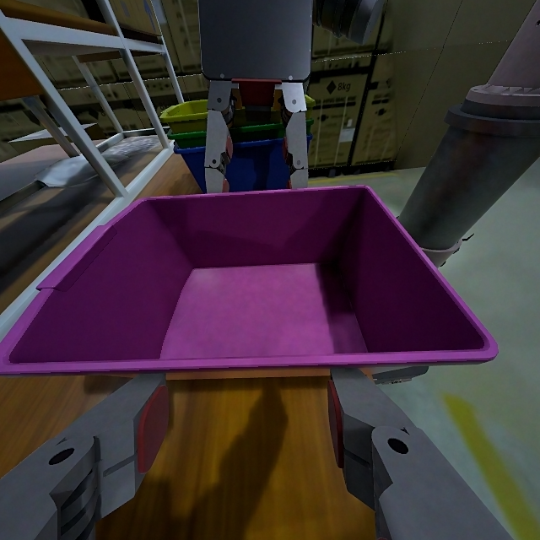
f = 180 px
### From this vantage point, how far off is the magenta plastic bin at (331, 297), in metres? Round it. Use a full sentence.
In this image, the depth of the magenta plastic bin at (331, 297) is roughly 0.29 meters.

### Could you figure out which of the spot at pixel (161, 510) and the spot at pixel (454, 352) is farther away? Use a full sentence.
Of the spot at pixel (161, 510) and the spot at pixel (454, 352), the one sitting further away is the spot at pixel (161, 510).

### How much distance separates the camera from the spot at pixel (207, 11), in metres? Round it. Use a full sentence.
The spot at pixel (207, 11) sits 0.22 meters from the camera.

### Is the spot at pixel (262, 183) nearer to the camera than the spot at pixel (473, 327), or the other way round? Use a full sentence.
Weighing the spot at pixel (473, 327) against the spot at pixel (262, 183) for camera distance, the nearer is the spot at pixel (473, 327).

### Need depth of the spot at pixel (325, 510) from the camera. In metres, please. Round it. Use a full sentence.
The z-distance from the camera to the spot at pixel (325, 510) is 0.16 meters.

